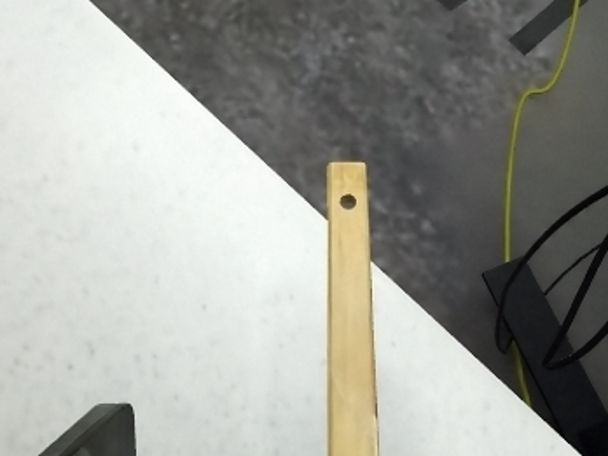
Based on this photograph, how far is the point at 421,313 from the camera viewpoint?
1.114ft

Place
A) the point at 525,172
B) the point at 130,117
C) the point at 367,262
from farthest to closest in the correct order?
1. the point at 525,172
2. the point at 130,117
3. the point at 367,262

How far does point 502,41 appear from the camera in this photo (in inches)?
56.91

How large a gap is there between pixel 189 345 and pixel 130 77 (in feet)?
0.443

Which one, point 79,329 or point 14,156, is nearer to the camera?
point 79,329

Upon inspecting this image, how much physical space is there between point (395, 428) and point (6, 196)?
19.9 centimetres

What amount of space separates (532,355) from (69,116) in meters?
0.896

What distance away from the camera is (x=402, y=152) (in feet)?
4.469

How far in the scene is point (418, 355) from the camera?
333mm

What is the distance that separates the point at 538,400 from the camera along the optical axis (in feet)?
3.925

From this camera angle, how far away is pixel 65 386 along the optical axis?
0.331 metres

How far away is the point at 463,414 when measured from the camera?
323 mm

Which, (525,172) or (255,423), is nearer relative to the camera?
(255,423)

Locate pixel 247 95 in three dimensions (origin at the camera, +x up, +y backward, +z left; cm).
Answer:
(23.1, -141.2, 9.8)

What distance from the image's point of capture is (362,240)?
0.253 meters

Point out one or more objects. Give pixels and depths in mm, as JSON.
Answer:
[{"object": "spatula", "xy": [343, 322], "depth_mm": 242}]

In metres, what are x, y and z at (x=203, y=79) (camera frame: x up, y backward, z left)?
(0.260, -1.426, 0.175)

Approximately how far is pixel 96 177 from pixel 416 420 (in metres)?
0.176
